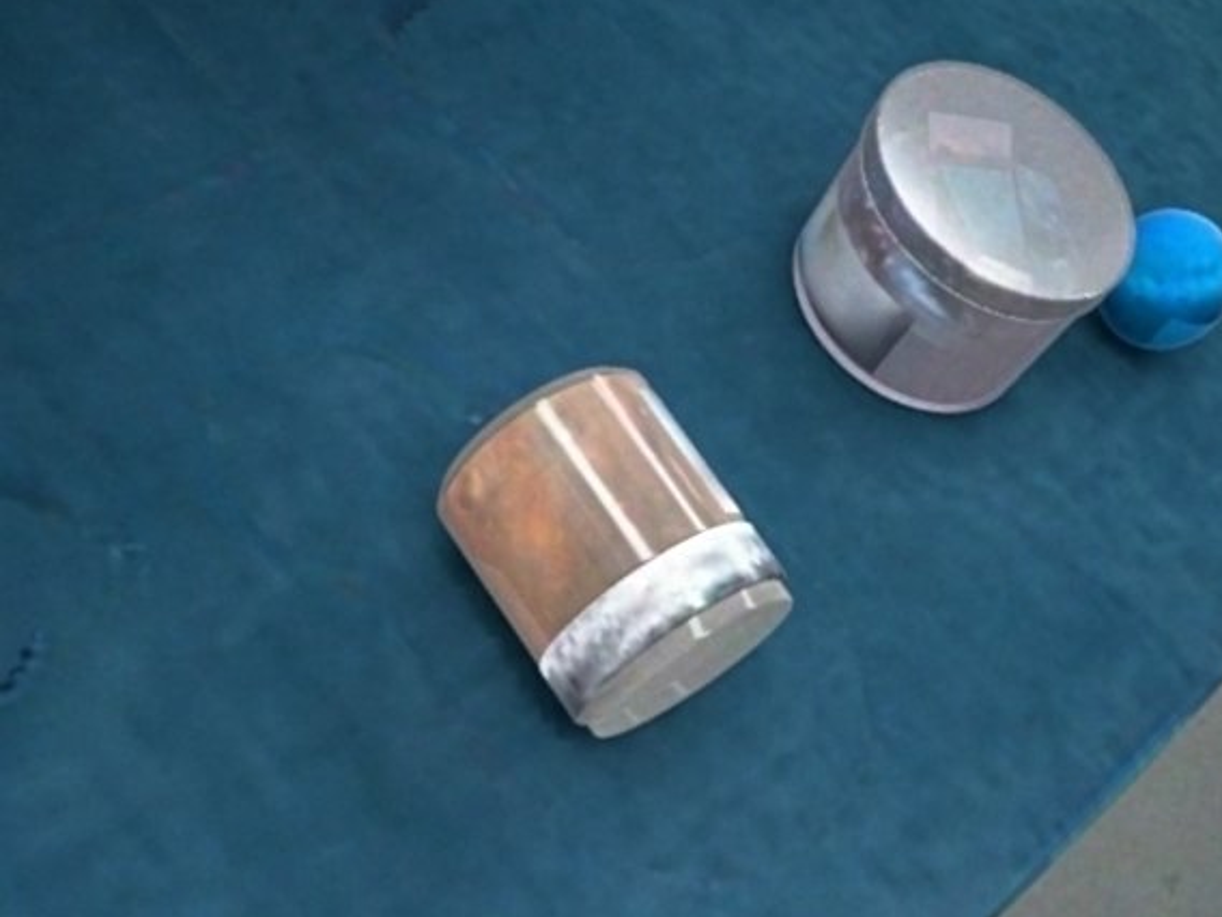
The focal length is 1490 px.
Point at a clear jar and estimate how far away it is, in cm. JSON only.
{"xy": [601, 481], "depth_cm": 38.3}
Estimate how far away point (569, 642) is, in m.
0.386
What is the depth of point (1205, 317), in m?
0.561
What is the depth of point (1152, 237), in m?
0.555
